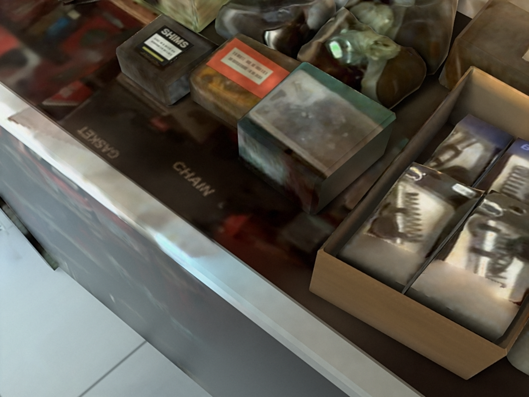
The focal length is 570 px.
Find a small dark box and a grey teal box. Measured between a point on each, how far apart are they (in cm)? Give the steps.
Small dark box: at (158, 53), depth ≈ 53.4 cm
Grey teal box: at (291, 123), depth ≈ 46.3 cm
Offset in the image plane ≈ 14.3 cm
Depth offset = 53.4 - 46.3 = 7.1 cm
Distance = √(offset in the image plane² + depth offset²) = √(14.3² + 7.1²) = 16.0 cm
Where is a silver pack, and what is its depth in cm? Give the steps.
Pixel: (419, 190)
Edge pixels: (381, 200), (439, 247)
Apparent size = √((439 - 381)² + (247 - 200)²) = 75 px
Physical size ≈ 5.4 cm
Distance from the camera = focal length × physical size / apparent size = 570 × 5.4 / 75 = 41.0 cm
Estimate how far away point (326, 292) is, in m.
0.44
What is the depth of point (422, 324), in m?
0.39
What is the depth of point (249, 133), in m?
0.46
